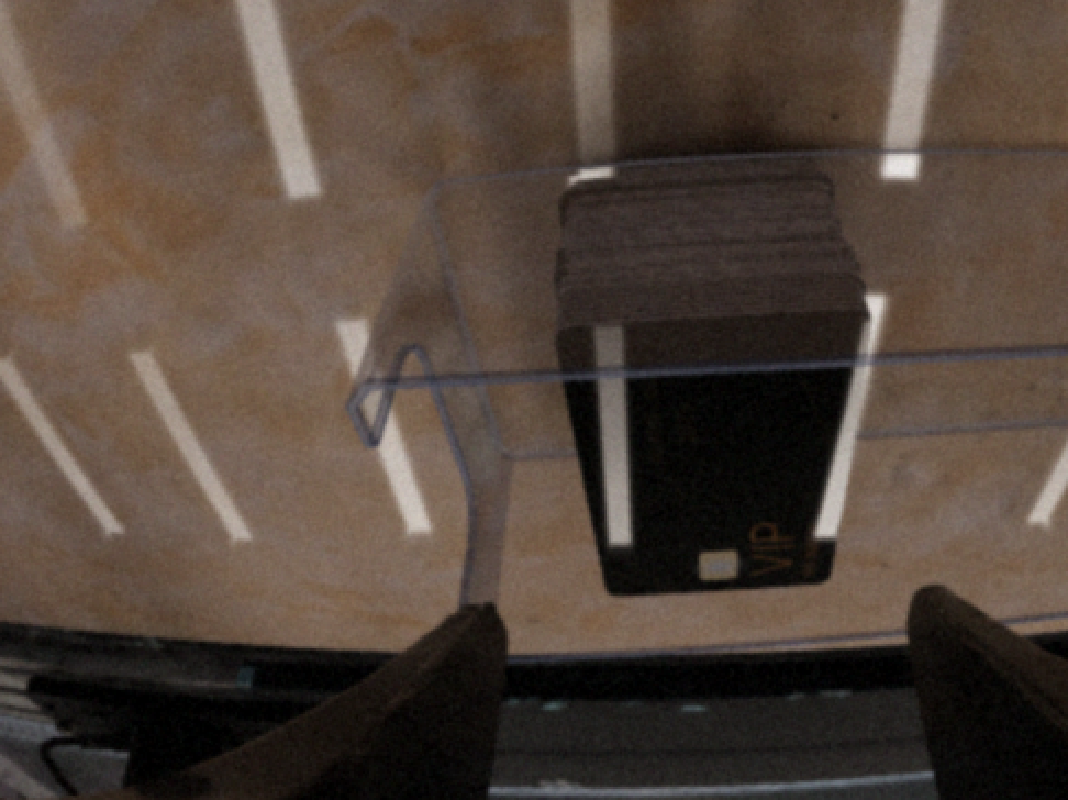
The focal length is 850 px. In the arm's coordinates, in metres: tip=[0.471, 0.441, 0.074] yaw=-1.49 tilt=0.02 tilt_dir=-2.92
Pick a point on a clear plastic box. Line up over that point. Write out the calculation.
Clear plastic box: at (1038, 385)
Spot straight below the gripper: (688, 428)
Error right in the image ≈ 0.099 m
Error up in the image ≈ -0.045 m (measured in the arm's xy plane; from this camera angle, the point appears above the landing spot)
Image right, in the arm's axes = (cos(yaw), sin(yaw)) = (cos(-1.49), sin(-1.49)) = (0.081, -0.997)
Image up, in the arm's axes = (-sin(yaw), cos(yaw)) = (0.997, 0.081)
Move = error right × image right + error up × image up = 0.099 × (0.081, -0.997) + (-0.045) × (0.997, 0.081) = (-0.037, -0.102) m
Target = tip + move = (0.471, 0.441) + (-0.037, -0.102) = (0.434, 0.339) m
Length of the move = √((-0.037)² + (-0.102)²) = 0.109 m
Lined up before the move (within 0.02 m)? 0.109 ≥ 0.02, so no
